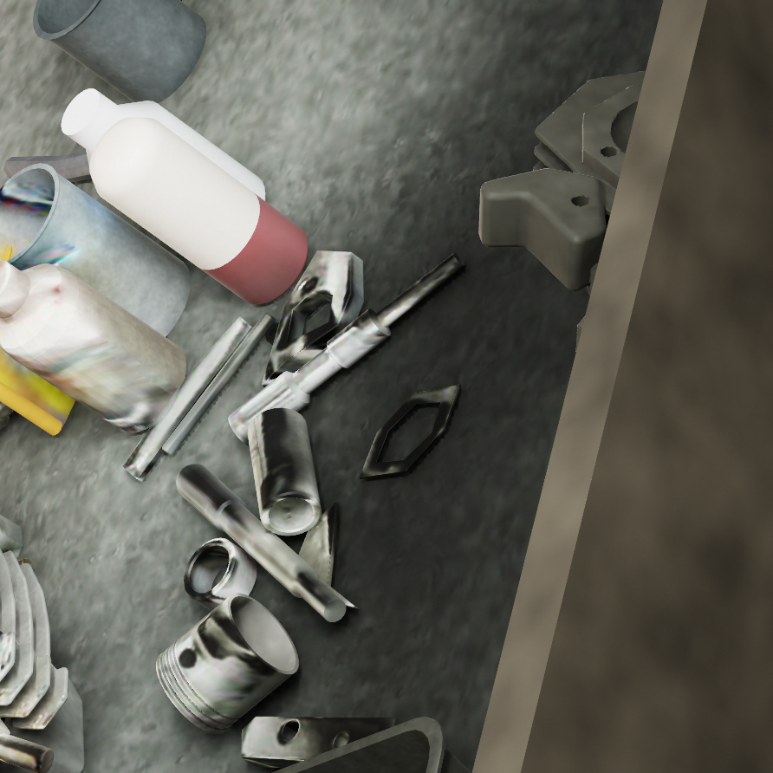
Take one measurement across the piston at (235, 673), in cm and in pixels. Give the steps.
Real span: about 4.8 cm
Opposite edges: (195, 625), (259, 702)
Span in pixels = sqrt((259 - 195)^2 + (702 - 625)^2) = 100 px
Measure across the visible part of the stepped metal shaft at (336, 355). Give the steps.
Real span: about 14.7 cm
Opposite edges: (236, 434), (461, 258)
Span in pixels = sqrt((461 - 236)^2 + (434 - 258)^2) = 286 px
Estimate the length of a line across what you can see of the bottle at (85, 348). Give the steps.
Real span: about 5.4 cm
Opposite edges: (58, 389), (117, 304)
Span in pixels = sqrt((117 - 58)^2 + (389 - 304)^2) = 103 px
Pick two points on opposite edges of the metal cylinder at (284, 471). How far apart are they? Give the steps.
Real span: about 3.0 cm
Opposite edges: (254, 476), (314, 467)
Span in pixels = sqrt((314 - 254)^2 + (476 - 467)^2) = 61 px
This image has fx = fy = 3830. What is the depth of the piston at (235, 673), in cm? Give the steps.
Distance from the camera = focal length * real span / span in pixels = 3830 * 4.8 / 100 = 183.8 cm
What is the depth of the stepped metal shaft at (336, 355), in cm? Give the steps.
Distance from the camera = focal length * real span / span in pixels = 3830 * 14.7 / 286 = 196.9 cm
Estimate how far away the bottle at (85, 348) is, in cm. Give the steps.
Distance from the camera = focal length * real span / span in pixels = 3830 * 5.4 / 103 = 200.8 cm
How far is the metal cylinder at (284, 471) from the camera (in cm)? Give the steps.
Distance from the camera = focal length * real span / span in pixels = 3830 * 3.0 / 61 = 188.4 cm
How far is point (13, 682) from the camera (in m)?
1.834
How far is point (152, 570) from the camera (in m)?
1.951
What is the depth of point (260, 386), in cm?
196.2
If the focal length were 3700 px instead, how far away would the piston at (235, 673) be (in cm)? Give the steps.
Distance from the camera = focal length * real span / span in pixels = 3700 * 4.8 / 100 = 177.6 cm
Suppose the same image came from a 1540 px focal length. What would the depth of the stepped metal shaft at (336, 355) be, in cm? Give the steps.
Distance from the camera = focal length * real span / span in pixels = 1540 * 14.7 / 286 = 79.2 cm
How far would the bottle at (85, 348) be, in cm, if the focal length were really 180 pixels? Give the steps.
Distance from the camera = focal length * real span / span in pixels = 180 * 5.4 / 103 = 9.4 cm
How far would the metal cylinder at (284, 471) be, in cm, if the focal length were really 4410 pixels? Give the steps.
Distance from the camera = focal length * real span / span in pixels = 4410 * 3.0 / 61 = 216.9 cm
